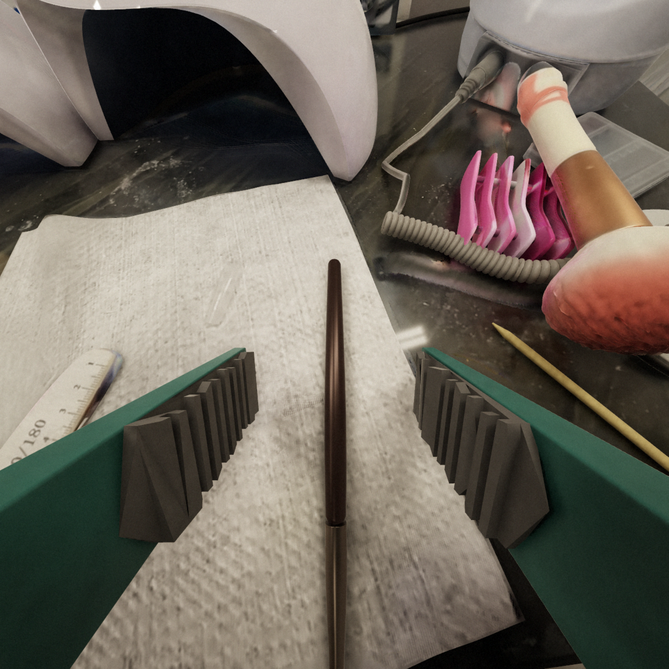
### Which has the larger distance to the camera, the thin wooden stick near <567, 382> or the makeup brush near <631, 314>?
The thin wooden stick.

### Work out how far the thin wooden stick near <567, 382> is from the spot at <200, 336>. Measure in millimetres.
161 millimeters.

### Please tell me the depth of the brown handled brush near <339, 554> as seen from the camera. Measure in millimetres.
67 millimeters.

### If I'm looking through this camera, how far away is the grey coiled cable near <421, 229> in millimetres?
107 millimeters.

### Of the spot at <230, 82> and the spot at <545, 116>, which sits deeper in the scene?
The spot at <230, 82>.

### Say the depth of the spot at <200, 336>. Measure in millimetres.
101 millimeters.

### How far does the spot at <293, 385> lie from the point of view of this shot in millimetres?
93 millimeters.

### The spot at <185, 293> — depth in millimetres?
109 millimeters.

